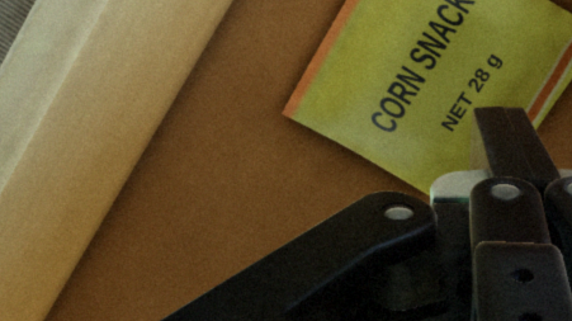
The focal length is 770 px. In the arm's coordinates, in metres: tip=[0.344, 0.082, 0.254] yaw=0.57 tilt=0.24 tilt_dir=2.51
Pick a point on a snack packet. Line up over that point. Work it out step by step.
Snack packet: at (365, 75)
Spot straight below the gripper: (455, 53)
Offset right in the picture ≈ -0.045 m
Offset up in the picture ≈ -0.011 m
Picture right, in the arm's axes = (cos(yaw), sin(yaw)) = (cos(0.57), sin(0.57)) = (0.842, 0.540)
Picture up, in the arm's axes = (-sin(yaw), cos(yaw)) = (-0.540, 0.842)
Move = offset right × picture right + offset up × picture up = -0.045 × (0.842, 0.540) + (-0.011) × (-0.540, 0.842) = (-0.032, -0.034) m
Target = tip + move = (0.344, 0.082) + (-0.032, -0.034) = (0.312, 0.048) m
Length of the move = √((-0.032)² + (-0.034)²) = 0.047 m
Lined up already (within 0.02 m)? 0.047 ≥ 0.02, so no
